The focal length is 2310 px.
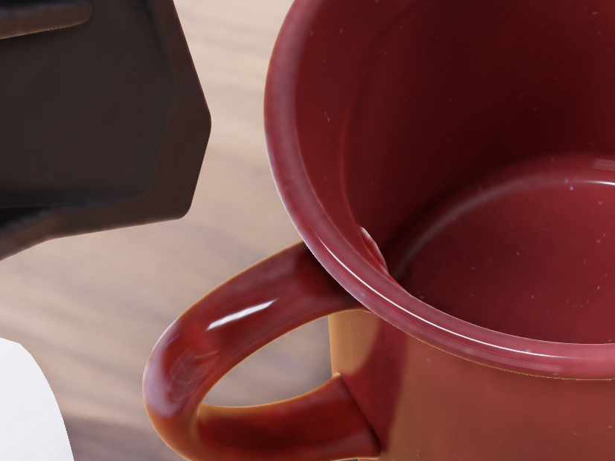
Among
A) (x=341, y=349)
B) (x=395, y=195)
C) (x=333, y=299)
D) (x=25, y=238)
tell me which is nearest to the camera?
(x=25, y=238)

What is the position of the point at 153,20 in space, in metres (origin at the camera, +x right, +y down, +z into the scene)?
(-0.016, -0.022, 0.238)

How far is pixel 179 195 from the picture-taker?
0.255 m

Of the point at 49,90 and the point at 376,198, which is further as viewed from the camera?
the point at 376,198

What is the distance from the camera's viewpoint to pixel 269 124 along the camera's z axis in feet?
1.078

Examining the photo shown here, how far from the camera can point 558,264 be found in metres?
0.400

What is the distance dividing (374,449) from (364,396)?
0.035 ft

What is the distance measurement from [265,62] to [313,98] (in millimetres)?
98

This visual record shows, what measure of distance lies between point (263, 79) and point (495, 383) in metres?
0.124

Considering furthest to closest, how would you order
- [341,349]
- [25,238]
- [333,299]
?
[341,349]
[333,299]
[25,238]

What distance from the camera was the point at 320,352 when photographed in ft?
1.311

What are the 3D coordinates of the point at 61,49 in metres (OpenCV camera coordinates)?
(-0.024, -0.018, 0.228)

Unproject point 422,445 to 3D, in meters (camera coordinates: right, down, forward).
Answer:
(0.018, 0.033, 0.352)

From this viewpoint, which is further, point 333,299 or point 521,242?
point 521,242

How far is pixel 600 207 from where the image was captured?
40.6cm

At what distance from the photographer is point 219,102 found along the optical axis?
431 millimetres

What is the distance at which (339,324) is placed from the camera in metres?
0.356

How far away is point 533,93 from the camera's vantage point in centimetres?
39.0

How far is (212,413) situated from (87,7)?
133 millimetres

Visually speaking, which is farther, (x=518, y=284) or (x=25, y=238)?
(x=518, y=284)

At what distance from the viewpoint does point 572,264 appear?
1.311ft

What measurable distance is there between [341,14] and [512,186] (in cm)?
7.5

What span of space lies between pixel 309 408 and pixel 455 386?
0.041 metres
